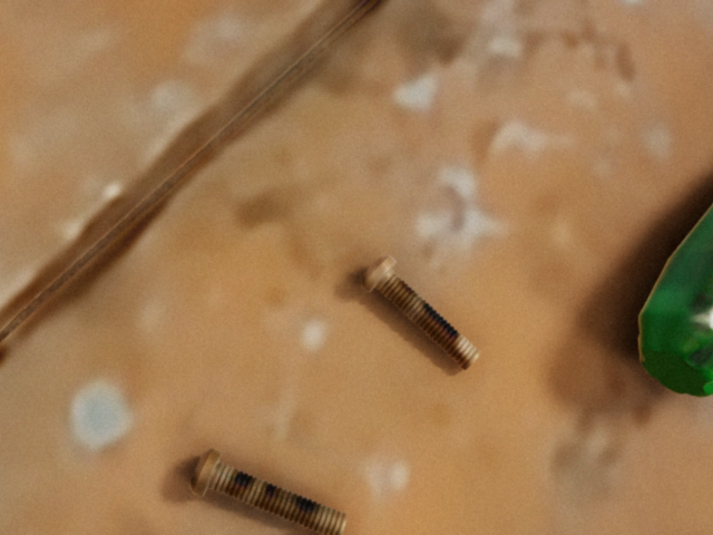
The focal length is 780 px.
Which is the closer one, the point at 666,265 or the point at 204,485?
the point at 204,485

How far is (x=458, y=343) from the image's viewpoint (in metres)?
0.159

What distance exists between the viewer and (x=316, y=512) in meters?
0.145

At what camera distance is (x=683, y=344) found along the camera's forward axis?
147mm

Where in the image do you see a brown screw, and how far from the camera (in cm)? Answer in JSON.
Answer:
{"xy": [427, 319], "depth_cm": 16.0}

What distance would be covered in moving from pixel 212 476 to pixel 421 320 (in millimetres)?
51

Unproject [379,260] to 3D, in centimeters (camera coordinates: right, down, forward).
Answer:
(0.5, -0.1, 16.0)

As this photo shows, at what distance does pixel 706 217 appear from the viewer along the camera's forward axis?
0.164 metres

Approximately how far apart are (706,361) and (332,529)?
77 mm

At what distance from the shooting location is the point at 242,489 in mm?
144

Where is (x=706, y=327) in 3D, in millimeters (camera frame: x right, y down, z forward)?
(66, 11, 145)

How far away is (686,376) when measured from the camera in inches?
5.91

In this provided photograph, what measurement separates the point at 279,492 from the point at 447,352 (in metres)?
0.044

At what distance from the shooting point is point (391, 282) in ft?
0.527

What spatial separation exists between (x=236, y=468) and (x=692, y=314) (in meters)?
0.091

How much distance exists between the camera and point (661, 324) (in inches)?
5.97
